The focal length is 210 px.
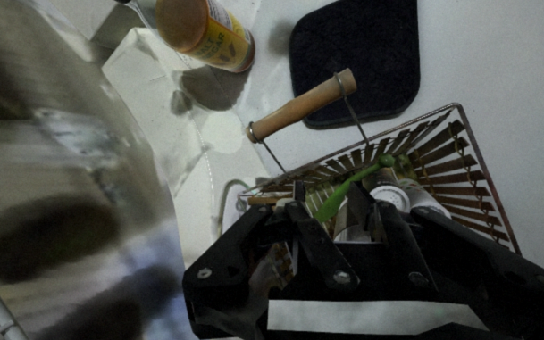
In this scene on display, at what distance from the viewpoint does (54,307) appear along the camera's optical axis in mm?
353

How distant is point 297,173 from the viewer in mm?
341

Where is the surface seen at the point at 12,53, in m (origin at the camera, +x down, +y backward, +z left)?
(-0.250, -0.474, 0.546)

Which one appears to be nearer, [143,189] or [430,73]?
[430,73]

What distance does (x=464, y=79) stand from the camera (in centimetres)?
23.2

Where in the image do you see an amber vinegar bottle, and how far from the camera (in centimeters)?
[196, 17], 20.2 centimeters

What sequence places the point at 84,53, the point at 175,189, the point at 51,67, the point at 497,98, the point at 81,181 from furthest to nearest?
the point at 84,53, the point at 51,67, the point at 81,181, the point at 175,189, the point at 497,98

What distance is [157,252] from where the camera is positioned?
50.5cm

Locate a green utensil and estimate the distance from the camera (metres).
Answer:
[329,204], 0.313 metres

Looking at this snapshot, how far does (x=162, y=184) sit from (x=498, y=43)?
2.314 ft

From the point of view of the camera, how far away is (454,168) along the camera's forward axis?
0.204 meters

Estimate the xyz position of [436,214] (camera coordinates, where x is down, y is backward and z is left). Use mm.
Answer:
(24, -105, -90)

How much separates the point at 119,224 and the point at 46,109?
0.290 meters

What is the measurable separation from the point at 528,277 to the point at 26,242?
570 millimetres

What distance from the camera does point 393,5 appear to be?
0.226 metres

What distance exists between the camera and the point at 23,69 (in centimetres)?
47.6

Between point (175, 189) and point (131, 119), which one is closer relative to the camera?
point (175, 189)

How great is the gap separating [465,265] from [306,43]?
286 mm

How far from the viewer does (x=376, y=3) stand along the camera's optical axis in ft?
0.761
